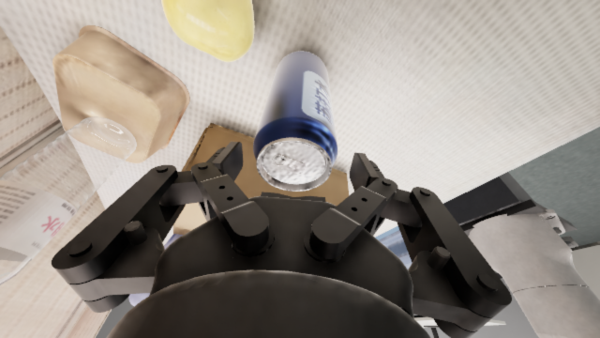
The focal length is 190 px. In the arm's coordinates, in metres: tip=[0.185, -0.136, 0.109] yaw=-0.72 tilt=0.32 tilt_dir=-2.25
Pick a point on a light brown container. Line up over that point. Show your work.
Light brown container: pixel (112, 89)
Going straight down, the gripper lands at: (303, 81)
Gap right in the image ≈ -0.210 m
Gap up in the image ≈ -0.007 m
Image right, in the arm's axes = (cos(yaw), sin(yaw)) = (cos(-0.72), sin(-0.72)) = (0.752, -0.659)
Image up, in the arm's axes = (-sin(yaw), cos(yaw)) = (0.659, 0.752)
Move = gap right × image right + gap up × image up = -0.210 × (0.752, -0.659) + (-0.007) × (0.659, 0.752) = (-0.163, 0.133) m
New position = tip + move = (0.185, -0.136) + (-0.163, 0.133) = (0.022, -0.003) m
Length of the move = √((-0.163)² + 0.133²) = 0.210 m
Lined up already (within 0.02 m)? 0.210 ≥ 0.02, so no
